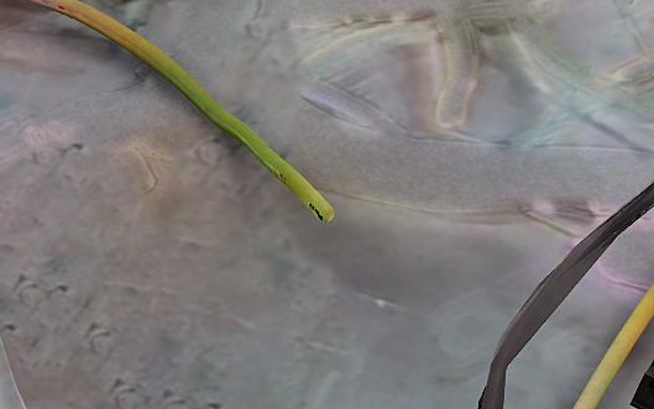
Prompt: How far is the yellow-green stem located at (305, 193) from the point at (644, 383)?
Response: 8.4 inches

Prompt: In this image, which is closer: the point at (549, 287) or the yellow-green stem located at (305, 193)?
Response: the point at (549, 287)

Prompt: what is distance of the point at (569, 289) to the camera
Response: 25.8 inches

